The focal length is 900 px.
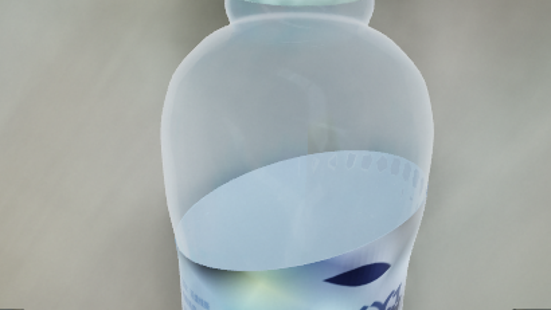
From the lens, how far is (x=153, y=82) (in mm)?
218

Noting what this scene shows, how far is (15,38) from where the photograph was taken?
8.59 inches

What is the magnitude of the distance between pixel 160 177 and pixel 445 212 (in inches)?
2.81

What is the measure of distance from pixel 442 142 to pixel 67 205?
0.321ft

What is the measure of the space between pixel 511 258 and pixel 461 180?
2.4 centimetres

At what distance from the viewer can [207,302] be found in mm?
183

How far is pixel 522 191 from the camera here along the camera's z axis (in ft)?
0.709

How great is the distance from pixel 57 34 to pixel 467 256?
114mm

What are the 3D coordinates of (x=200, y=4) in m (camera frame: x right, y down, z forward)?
(-0.017, -0.035, 0.208)

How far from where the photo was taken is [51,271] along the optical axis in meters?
0.244

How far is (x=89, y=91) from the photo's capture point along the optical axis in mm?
221

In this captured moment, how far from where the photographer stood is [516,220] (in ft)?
0.719

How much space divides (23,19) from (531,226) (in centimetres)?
13.2

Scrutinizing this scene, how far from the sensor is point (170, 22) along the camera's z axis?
21.1 cm

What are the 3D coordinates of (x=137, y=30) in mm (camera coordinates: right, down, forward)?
(-33, -30, 213)

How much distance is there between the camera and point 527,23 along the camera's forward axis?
0.200m

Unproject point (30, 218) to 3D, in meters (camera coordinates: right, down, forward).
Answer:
(-0.066, 0.017, 0.238)
